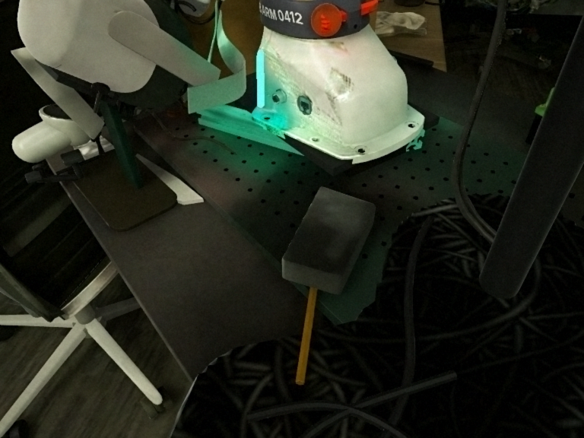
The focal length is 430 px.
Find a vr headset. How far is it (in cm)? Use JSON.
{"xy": [120, 58], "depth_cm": 36.9}
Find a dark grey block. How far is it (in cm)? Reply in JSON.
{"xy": [332, 258], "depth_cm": 35.8}
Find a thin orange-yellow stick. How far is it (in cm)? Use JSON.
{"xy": [303, 349], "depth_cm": 32.1}
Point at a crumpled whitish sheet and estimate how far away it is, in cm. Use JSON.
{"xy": [386, 26], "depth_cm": 125.3}
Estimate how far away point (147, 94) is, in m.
0.416
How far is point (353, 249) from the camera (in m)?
0.367
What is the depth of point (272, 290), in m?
0.394
